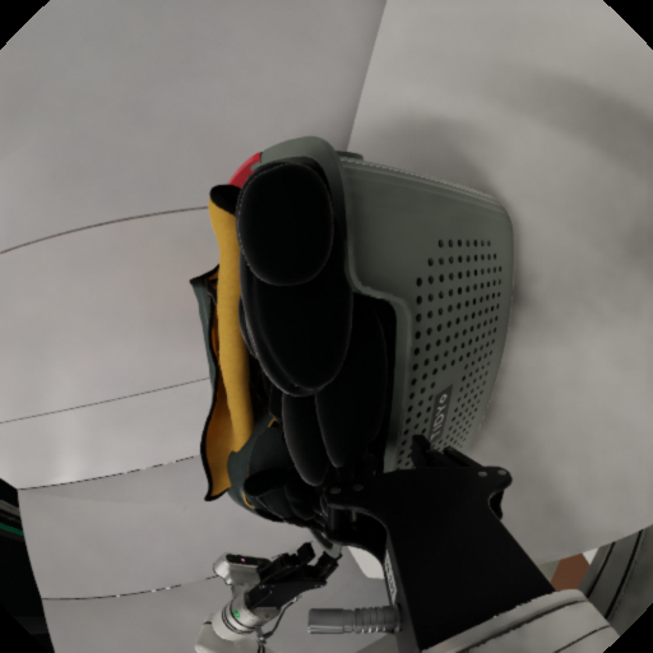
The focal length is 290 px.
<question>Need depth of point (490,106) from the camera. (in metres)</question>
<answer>0.194</answer>
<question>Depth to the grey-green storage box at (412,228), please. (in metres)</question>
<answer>0.147</answer>
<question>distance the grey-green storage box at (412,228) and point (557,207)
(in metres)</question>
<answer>0.153</answer>
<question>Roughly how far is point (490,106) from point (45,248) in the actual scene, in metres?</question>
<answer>0.566</answer>
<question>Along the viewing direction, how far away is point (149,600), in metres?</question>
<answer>0.481</answer>
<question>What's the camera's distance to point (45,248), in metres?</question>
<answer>0.270</answer>
